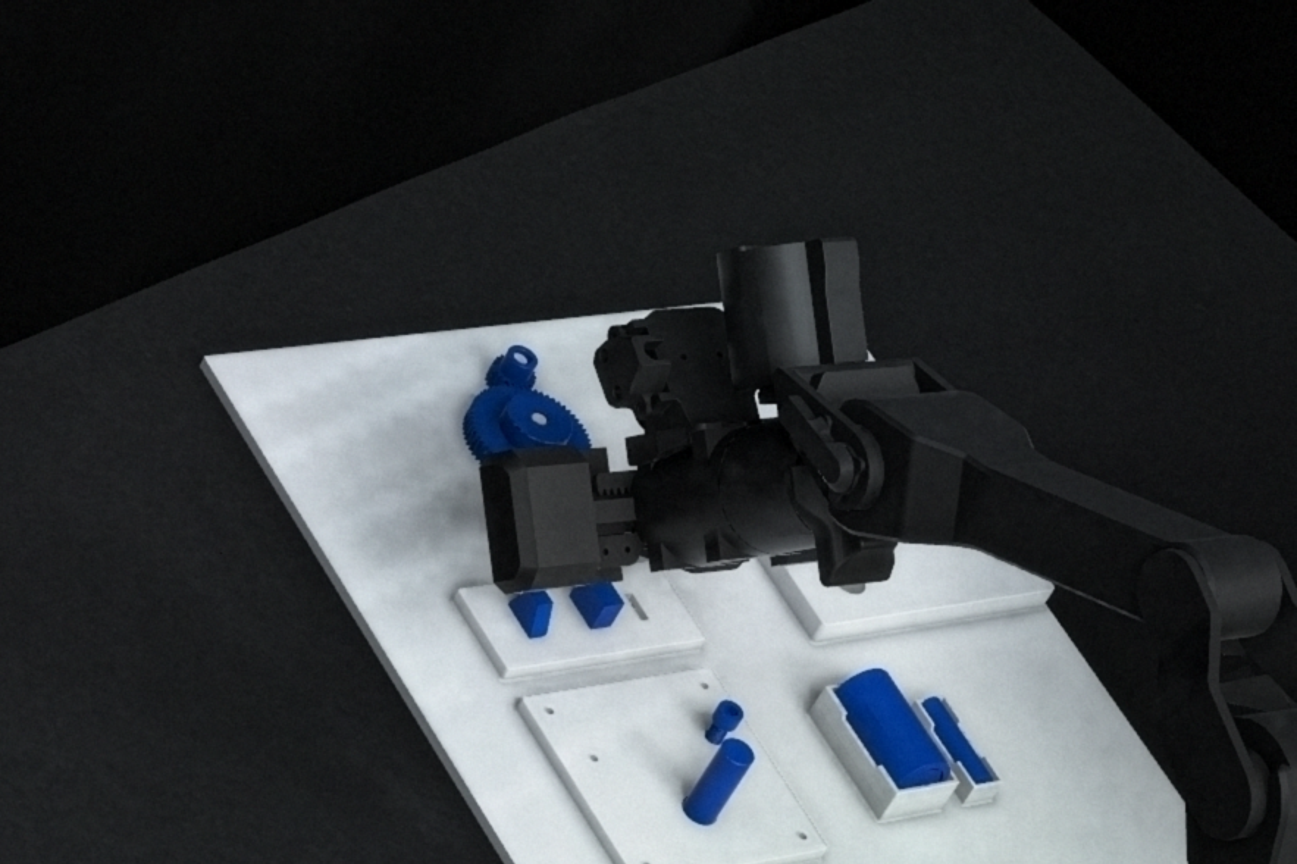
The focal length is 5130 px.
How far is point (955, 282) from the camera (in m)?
2.675
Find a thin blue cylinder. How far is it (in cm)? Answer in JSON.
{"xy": [977, 770], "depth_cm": 238.0}
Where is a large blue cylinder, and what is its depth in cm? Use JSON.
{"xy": [907, 748], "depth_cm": 234.5}
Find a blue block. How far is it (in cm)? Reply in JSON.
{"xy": [608, 601], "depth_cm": 234.0}
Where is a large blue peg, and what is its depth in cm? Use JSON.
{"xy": [699, 808], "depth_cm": 228.3}
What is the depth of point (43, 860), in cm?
213.0
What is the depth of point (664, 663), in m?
2.365
